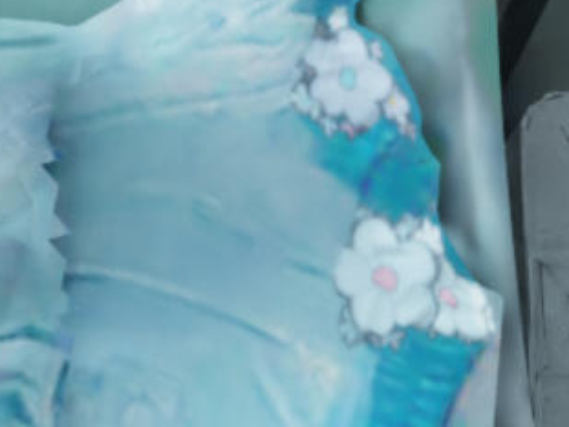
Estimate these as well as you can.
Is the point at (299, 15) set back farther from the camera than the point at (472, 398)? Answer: Yes
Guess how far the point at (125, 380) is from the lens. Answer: Around 4.8 inches
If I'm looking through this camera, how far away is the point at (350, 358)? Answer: Around 4.7 inches
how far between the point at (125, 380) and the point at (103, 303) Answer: Around 0.7 inches
